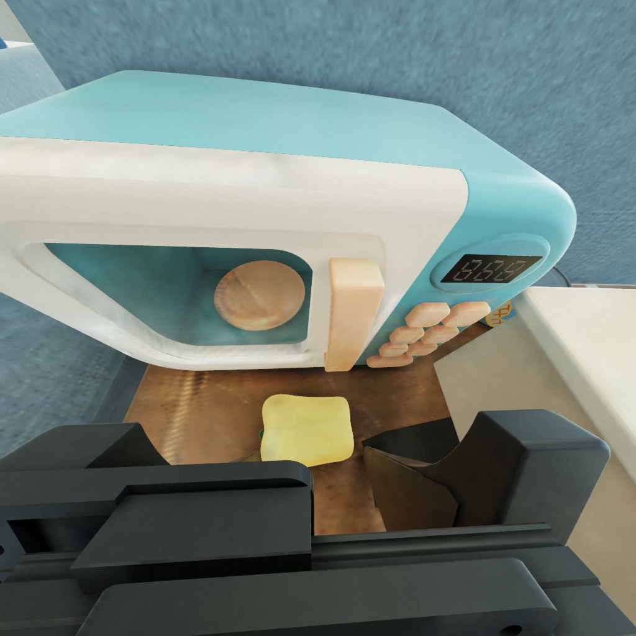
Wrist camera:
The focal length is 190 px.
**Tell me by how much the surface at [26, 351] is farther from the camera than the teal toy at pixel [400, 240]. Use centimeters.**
6.7 cm

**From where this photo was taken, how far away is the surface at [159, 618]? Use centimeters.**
1.9 cm

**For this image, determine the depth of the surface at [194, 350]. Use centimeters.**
14.0 cm

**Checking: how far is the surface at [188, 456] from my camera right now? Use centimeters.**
13.6 cm

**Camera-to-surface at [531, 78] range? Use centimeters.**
10.9 cm

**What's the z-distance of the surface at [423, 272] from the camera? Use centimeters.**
7.5 cm

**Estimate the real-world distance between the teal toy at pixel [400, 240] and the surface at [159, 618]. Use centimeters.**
8.1 cm

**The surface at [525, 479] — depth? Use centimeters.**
4.1 cm

